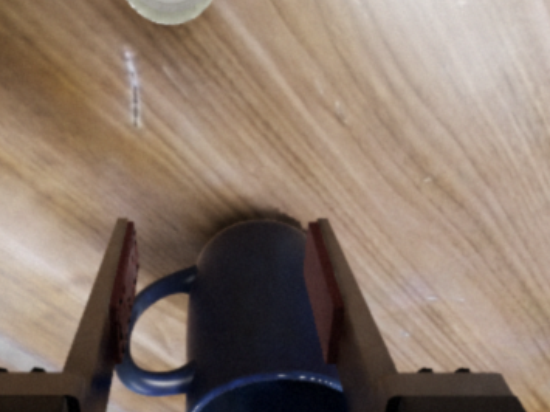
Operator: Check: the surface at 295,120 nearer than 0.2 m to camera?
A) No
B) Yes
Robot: A) No
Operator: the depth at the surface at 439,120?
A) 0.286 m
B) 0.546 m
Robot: A) 0.286 m
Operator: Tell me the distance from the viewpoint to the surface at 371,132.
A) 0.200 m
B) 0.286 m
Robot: B) 0.286 m
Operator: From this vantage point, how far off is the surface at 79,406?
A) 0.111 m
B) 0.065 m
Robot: A) 0.111 m
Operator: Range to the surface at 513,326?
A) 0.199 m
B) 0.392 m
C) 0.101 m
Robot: B) 0.392 m
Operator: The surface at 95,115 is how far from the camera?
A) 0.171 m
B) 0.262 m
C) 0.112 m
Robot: B) 0.262 m
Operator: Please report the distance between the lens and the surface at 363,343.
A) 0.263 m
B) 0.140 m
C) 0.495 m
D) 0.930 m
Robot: B) 0.140 m
